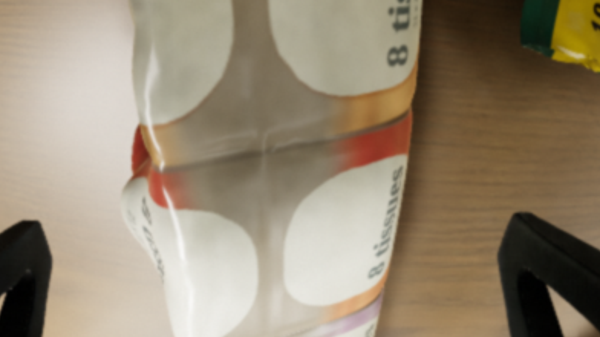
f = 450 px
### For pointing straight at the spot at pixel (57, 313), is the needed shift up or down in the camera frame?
Down

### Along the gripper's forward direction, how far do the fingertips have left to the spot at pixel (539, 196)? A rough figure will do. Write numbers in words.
Five centimetres

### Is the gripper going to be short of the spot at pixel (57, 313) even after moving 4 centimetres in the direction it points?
Yep

